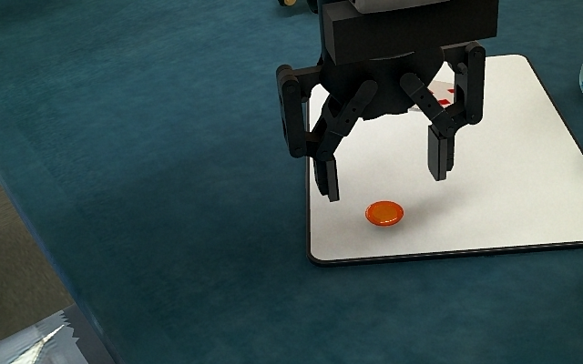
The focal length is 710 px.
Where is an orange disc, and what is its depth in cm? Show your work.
Pixel: (374, 212)
Endpoints: (365, 213), (403, 213)
Span in the image = 403 - 365 = 38 px
Real span ~ 2.8 cm
Depth = focal length * real span / span in the image = 710 * 2.8 / 38 = 52.3 cm
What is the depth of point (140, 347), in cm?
46.8
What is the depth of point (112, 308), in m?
0.502
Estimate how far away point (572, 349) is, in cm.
42.8
